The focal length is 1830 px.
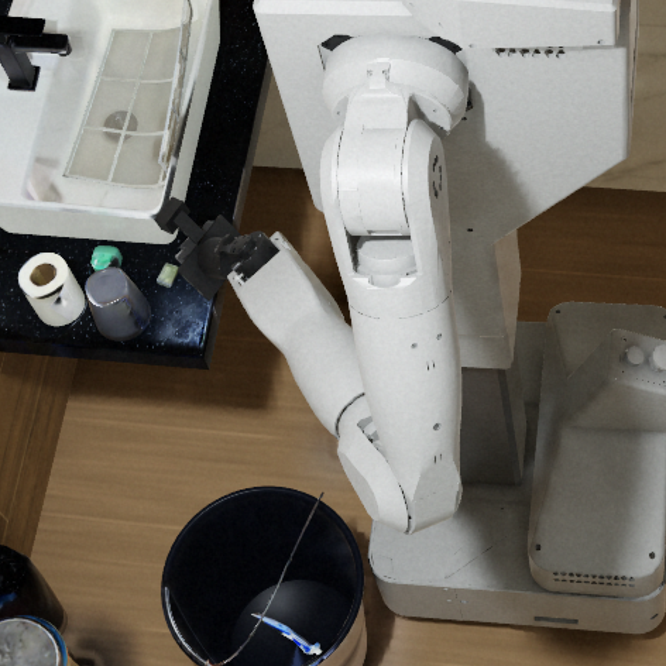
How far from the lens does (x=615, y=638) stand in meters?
3.230

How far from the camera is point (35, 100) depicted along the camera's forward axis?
2.769 meters

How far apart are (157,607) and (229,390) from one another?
1.479ft

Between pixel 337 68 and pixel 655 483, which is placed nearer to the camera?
pixel 337 68

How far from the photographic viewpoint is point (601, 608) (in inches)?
120.26

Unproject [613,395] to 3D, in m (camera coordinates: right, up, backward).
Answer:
(0.423, -0.095, -2.768)

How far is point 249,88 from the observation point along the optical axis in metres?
2.887

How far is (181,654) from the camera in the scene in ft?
10.942

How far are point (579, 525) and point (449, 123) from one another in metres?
1.140

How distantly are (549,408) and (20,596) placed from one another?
0.963 metres

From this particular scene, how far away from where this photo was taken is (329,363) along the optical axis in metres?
2.249

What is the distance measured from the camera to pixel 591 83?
1937 millimetres

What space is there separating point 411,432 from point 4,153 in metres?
0.986

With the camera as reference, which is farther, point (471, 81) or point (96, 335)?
point (96, 335)

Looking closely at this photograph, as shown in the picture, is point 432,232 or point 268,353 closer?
point 432,232

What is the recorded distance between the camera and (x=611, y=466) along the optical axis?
9.492 feet

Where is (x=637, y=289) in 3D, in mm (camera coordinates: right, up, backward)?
(583, 82, -3522)
